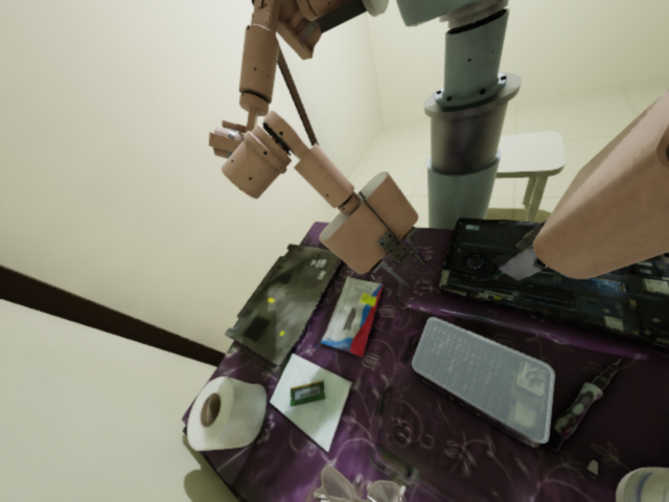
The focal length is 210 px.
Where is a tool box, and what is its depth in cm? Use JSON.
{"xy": [488, 393], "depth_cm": 27.7}
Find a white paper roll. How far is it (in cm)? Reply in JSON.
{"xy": [224, 424], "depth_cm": 31.8}
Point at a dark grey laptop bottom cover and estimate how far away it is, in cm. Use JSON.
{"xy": [297, 283], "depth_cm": 57.5}
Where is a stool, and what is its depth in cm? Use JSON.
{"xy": [525, 158], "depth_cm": 99.5}
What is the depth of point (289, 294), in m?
0.561
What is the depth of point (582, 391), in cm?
27.5
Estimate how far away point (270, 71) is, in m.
0.464
